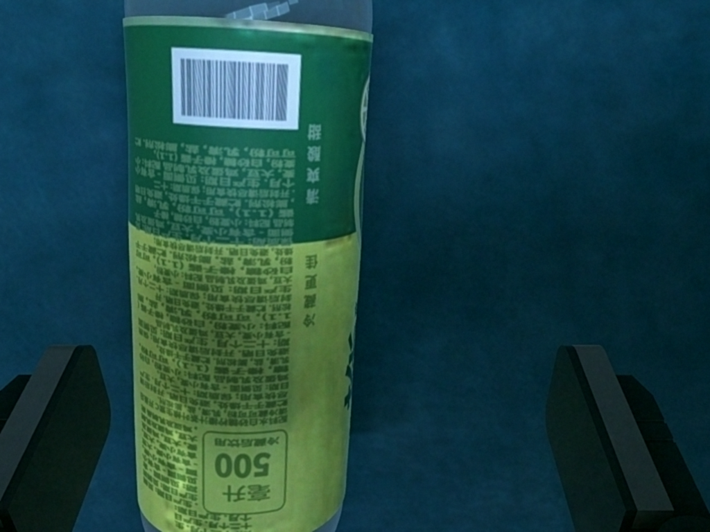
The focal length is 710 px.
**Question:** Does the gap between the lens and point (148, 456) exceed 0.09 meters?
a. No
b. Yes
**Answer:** b.

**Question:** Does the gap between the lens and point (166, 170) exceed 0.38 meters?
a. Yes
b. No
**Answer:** b.

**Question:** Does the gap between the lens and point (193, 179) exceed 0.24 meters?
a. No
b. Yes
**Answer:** a.

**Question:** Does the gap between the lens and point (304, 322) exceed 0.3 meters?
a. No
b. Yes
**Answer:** a.

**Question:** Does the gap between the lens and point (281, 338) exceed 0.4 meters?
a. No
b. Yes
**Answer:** a.

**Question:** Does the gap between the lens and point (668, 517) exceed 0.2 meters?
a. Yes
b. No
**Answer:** b.

